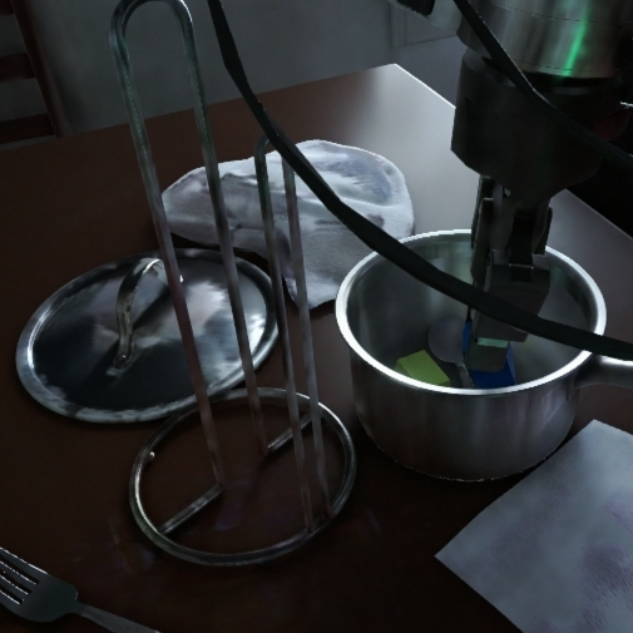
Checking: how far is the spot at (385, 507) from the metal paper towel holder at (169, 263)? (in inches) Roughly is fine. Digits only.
7
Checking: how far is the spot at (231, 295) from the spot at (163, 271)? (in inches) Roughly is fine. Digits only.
8
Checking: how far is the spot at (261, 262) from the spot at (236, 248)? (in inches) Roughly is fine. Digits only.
1
